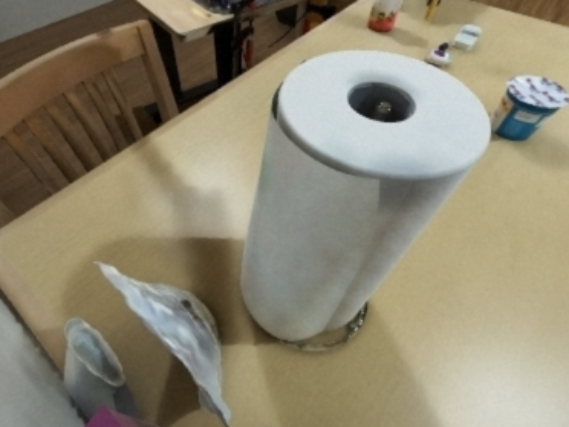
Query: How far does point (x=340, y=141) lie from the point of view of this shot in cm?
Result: 20
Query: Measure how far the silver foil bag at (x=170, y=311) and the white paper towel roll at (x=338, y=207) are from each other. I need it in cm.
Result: 18
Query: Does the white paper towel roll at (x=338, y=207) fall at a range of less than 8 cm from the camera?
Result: No.
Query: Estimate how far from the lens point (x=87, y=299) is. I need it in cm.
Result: 41
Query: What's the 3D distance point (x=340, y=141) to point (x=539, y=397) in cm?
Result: 40
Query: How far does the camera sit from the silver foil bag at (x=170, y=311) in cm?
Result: 29
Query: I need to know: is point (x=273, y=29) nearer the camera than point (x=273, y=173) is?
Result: No.
